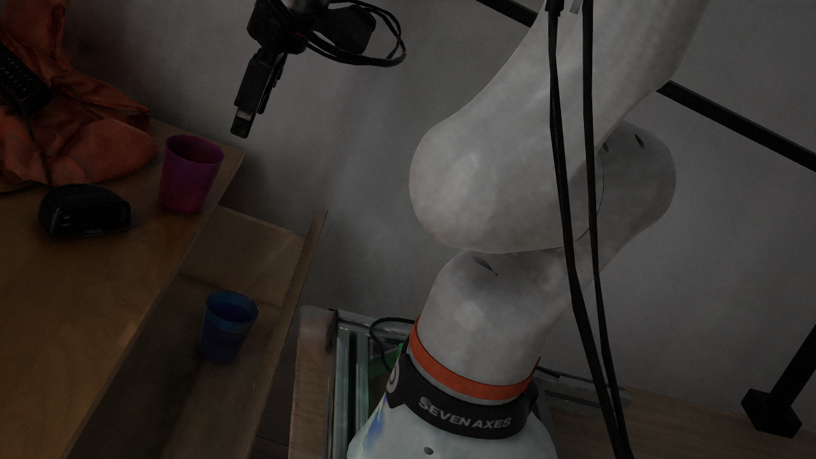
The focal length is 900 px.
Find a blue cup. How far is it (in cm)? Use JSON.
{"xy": [231, 334], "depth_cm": 126.8}
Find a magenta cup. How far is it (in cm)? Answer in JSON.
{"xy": [185, 164], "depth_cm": 112.7}
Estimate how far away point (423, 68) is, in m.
1.358
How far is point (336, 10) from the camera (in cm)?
109.5
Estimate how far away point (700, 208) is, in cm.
142.5
